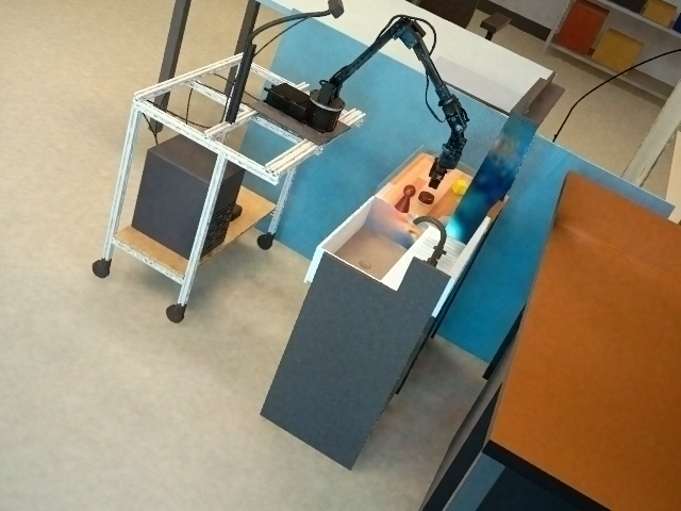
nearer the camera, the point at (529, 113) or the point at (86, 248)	The point at (529, 113).
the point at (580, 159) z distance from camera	7 ft.
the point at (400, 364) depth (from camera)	6 ft.
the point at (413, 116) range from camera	8 ft.
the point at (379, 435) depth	7 ft.
